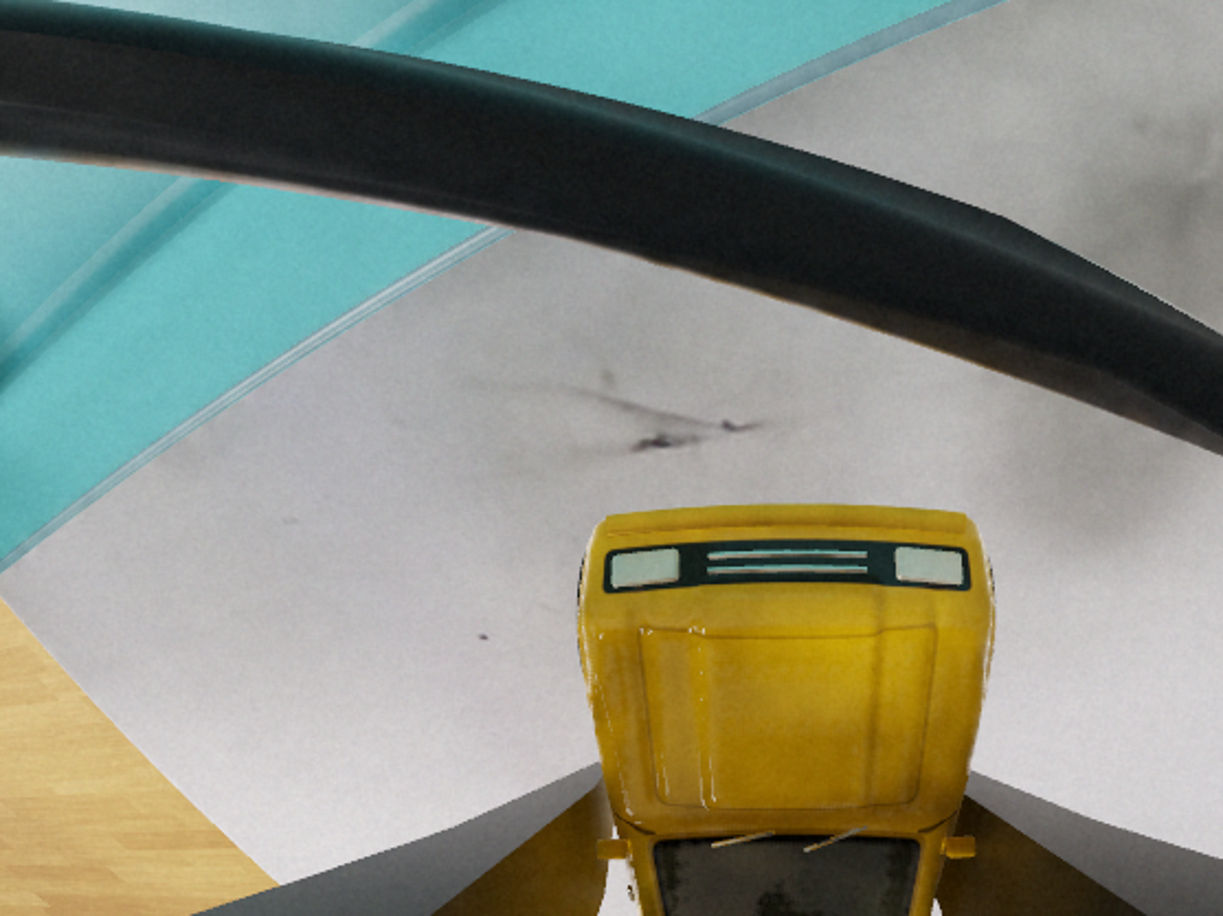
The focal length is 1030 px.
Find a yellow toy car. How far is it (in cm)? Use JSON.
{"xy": [850, 631], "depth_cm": 9.8}
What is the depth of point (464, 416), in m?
0.235
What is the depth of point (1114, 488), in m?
0.246
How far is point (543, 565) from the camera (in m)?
0.270
